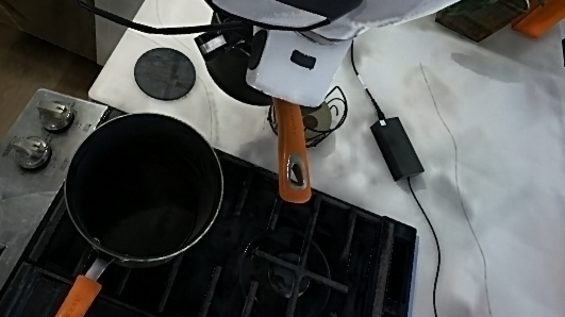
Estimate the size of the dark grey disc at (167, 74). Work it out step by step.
Real size ≈ 11.0 cm
Endpoints: (134, 74), (195, 74)
Size in pixels = 195 - 134 = 61 px
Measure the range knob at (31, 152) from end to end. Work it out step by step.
Real size ≈ 5.1 cm
Endpoints: (15, 152), (49, 152)
Size in pixels = 49 - 15 = 34 px
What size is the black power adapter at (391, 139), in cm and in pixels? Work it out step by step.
Real size ≈ 11.4 cm
Endpoints: (381, 119), (410, 177)
Size in pixels = √((410 - 381)² + (177 - 119)²) = 65 px
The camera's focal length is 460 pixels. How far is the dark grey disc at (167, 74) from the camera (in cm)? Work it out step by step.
Depth = focal length · real size / size in pixels = 460 · 11.0 / 61 = 83.0 cm
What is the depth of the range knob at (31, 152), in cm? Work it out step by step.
Depth = focal length · real size / size in pixels = 460 · 5.1 / 34 = 69.0 cm
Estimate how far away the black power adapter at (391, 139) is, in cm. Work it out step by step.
Depth = focal length · real size / size in pixels = 460 · 11.4 / 65 = 80.7 cm
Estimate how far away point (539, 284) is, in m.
0.78
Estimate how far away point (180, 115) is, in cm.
79.6
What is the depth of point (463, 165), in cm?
86.9
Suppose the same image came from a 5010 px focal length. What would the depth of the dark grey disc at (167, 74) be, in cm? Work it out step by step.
Depth = focal length · real size / size in pixels = 5010 · 11.0 / 61 = 903.4 cm
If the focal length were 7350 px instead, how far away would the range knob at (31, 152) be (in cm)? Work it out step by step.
Depth = focal length · real size / size in pixels = 7350 · 5.1 / 34 = 1102.5 cm
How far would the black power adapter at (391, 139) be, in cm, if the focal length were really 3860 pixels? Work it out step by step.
Depth = focal length · real size / size in pixels = 3860 · 11.4 / 65 = 677.0 cm
